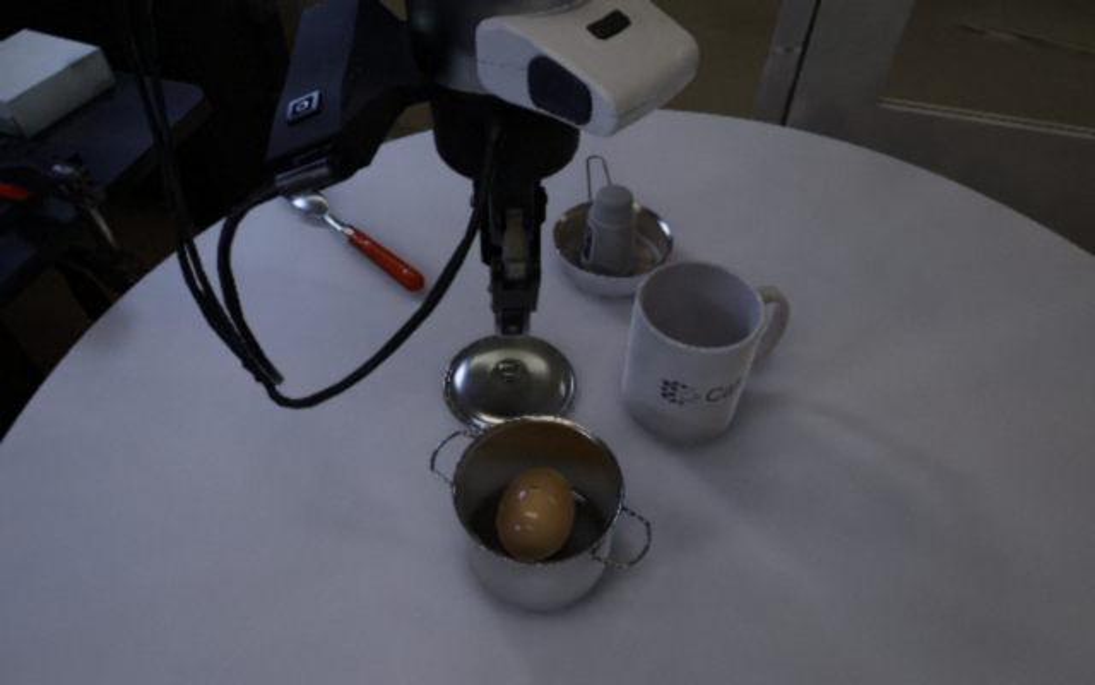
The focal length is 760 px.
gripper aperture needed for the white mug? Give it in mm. 81
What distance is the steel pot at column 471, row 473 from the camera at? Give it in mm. 447
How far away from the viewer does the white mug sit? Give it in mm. 553
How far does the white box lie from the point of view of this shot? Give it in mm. 678
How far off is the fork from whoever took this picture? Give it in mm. 618
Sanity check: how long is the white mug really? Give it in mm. 123
